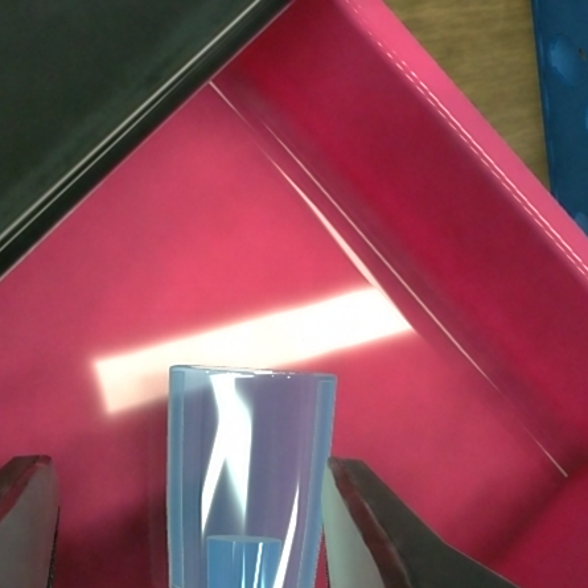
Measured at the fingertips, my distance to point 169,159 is 1.9 inches.
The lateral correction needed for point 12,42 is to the left.
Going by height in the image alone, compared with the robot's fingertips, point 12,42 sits higher.
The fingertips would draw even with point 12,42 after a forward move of 0.4 inches.
